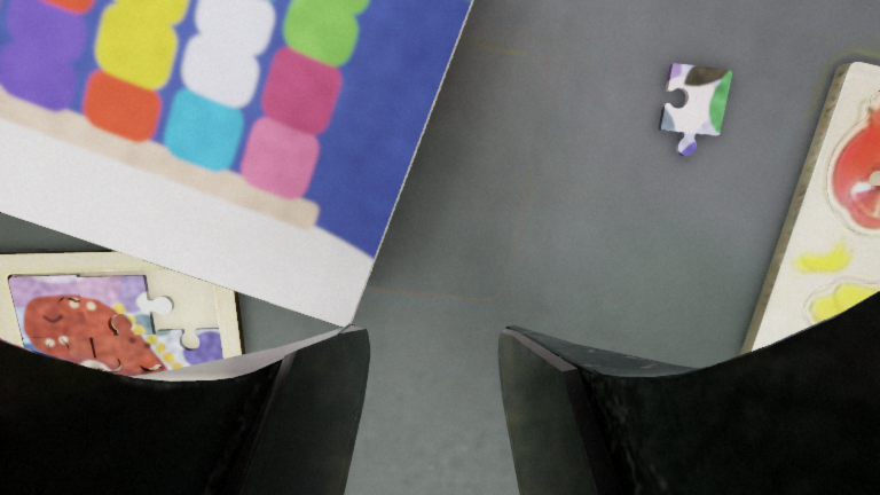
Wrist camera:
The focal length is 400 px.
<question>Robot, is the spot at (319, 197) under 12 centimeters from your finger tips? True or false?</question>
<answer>true</answer>
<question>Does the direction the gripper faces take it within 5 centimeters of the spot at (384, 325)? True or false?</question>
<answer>false</answer>
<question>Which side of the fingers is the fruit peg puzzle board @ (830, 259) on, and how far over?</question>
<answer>20 centimeters to the right</answer>
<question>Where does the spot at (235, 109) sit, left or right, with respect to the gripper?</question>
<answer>left</answer>
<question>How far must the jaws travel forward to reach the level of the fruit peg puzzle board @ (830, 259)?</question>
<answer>9 centimeters</answer>
